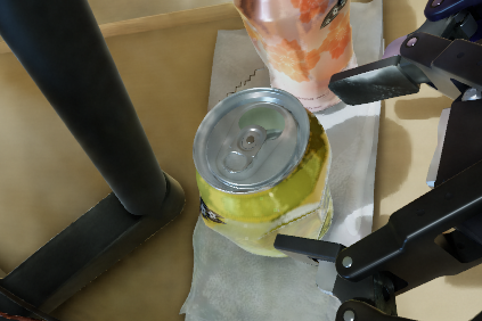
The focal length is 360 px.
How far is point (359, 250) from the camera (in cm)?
12.7
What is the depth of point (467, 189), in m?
0.103
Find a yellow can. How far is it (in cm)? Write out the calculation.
Position in the image: (241, 155)
Opposite edges: (196, 173), (329, 170)
Apparent span = sqrt((329 - 196)^2 + (173 - 170)^2) = 133 px
Real span ≈ 5.9 cm
Depth = focal length * real span / apparent span = 360 * 5.9 / 133 = 16.0 cm
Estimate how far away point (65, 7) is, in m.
0.137
